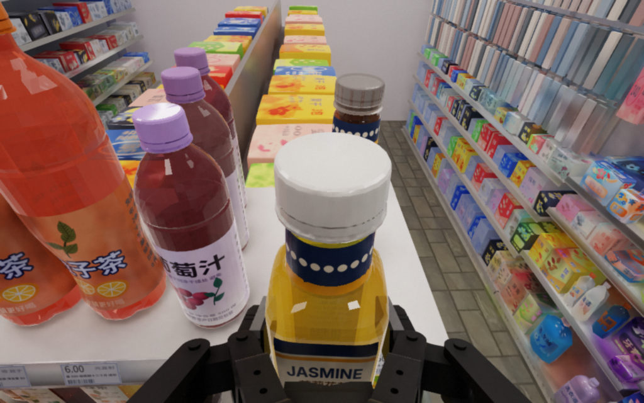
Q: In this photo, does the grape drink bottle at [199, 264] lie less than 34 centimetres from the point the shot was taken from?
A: yes
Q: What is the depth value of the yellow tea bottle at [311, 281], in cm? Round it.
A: 12 centimetres
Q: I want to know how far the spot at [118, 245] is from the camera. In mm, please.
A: 259 millimetres
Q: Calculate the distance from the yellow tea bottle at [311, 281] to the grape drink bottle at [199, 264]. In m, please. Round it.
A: 0.15 metres
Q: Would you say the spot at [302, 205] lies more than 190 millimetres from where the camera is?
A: no
